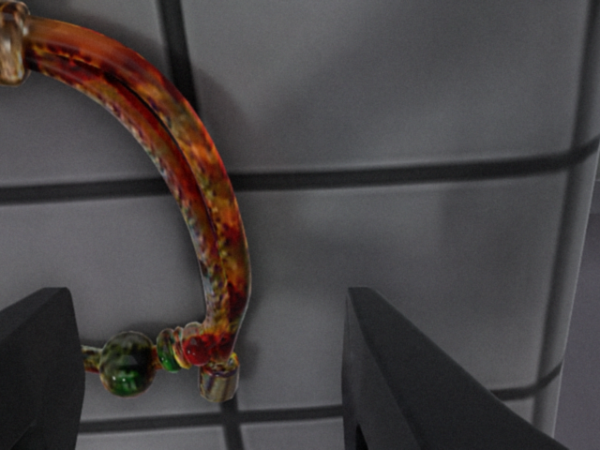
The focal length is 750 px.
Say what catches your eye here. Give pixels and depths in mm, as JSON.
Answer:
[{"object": "orange braided bead bracelet", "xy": [79, 55], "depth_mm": 79}]

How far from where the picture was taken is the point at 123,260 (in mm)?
97

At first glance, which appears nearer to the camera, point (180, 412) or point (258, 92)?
point (258, 92)

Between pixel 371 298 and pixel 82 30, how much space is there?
0.041 metres

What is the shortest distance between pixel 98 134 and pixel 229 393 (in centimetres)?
4.0

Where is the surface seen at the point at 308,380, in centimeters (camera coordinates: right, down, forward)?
(0.1, 2.2, 10.8)

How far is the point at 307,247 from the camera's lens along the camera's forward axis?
97 mm

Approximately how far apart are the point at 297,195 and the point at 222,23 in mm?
23

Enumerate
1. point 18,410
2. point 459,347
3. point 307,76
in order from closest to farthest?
point 18,410, point 307,76, point 459,347

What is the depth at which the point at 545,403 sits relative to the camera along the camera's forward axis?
11.5cm

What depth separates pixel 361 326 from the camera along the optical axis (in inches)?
2.62

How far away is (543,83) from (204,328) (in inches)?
2.04

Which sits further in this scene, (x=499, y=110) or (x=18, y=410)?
(x=499, y=110)

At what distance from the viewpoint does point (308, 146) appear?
8.9 centimetres

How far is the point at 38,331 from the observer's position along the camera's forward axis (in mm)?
69

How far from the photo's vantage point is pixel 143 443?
11.3 cm

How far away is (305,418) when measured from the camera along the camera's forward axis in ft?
0.364

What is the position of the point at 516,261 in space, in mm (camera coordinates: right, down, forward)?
(28, 5, 98)
